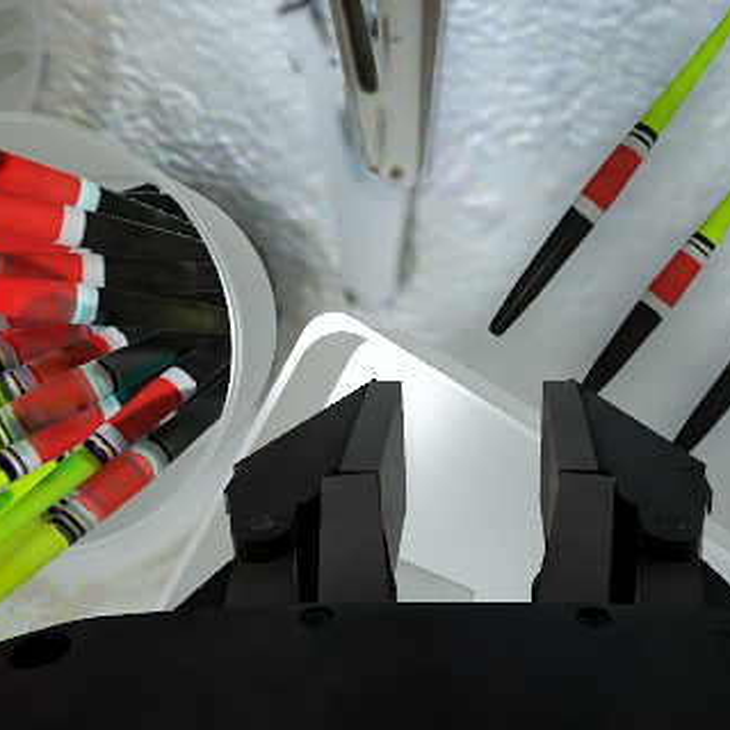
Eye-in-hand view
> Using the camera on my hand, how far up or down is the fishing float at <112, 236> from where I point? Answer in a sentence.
The tool-frame vertical offset from the gripper line to the fishing float at <112, 236> comes out to 0.028 m up.
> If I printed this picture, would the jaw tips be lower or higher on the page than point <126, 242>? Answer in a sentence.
The jaw tips are lower in the picture.
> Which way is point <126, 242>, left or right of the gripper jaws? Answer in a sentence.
To line up with point <126, 242>, the gripper must shift left.
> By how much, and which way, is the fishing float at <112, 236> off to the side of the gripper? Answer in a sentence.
For the fingers to line up with the fishing float at <112, 236>, the hand should shift 0.091 m to the left.
